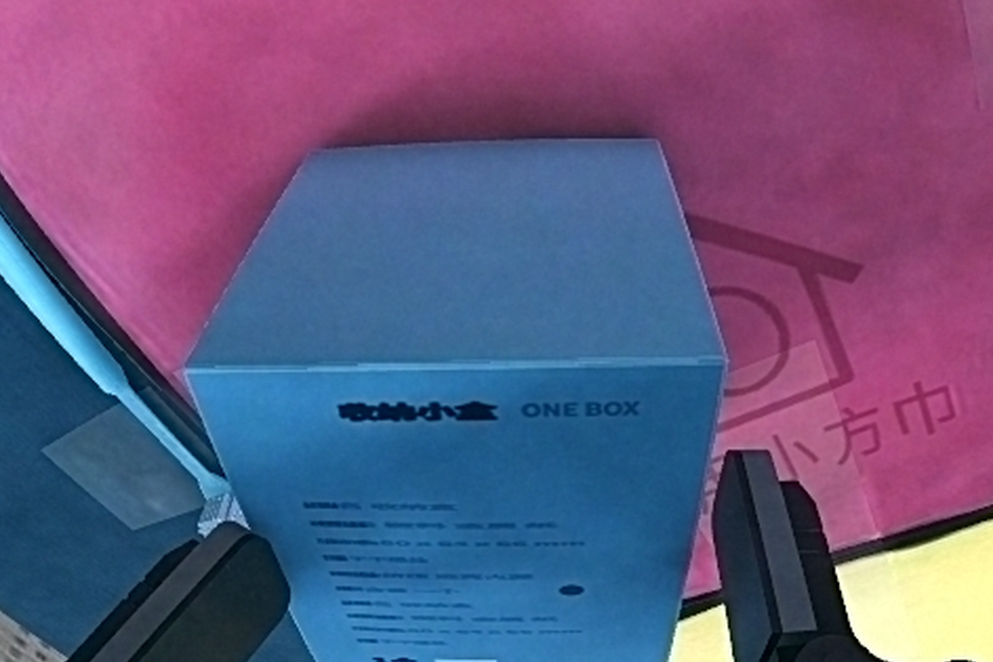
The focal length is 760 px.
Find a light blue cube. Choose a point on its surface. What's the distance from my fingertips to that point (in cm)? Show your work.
Where the fingertips would meet: at (487, 464), depth ≈ 13.5 cm
Light blue cube: at (470, 440), depth ≈ 10.0 cm
Forward = object depth − fingertip depth = 10.0 − 13.5 = -3.5 cm
Right of the fingertips ≈ 0.0 cm
Down from the fingertips ≈ -0.8 cm
Straight-line distance = √(forward² + right² + down²) = √((-3.5)² + 0.0² + (-0.8)²) = 3.6 cm
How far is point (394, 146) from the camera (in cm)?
14.5
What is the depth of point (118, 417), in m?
0.203
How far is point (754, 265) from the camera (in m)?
0.168
